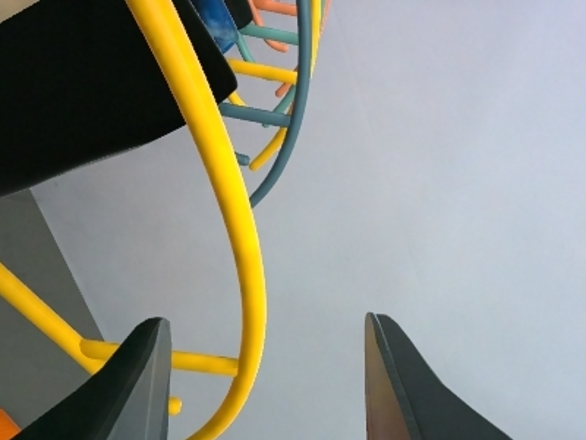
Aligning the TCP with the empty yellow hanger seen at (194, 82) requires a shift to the left.
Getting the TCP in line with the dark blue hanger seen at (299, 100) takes one centimetre right and four centimetres up.
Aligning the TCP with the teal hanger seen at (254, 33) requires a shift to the left.
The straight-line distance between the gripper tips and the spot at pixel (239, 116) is twenty-two centimetres.
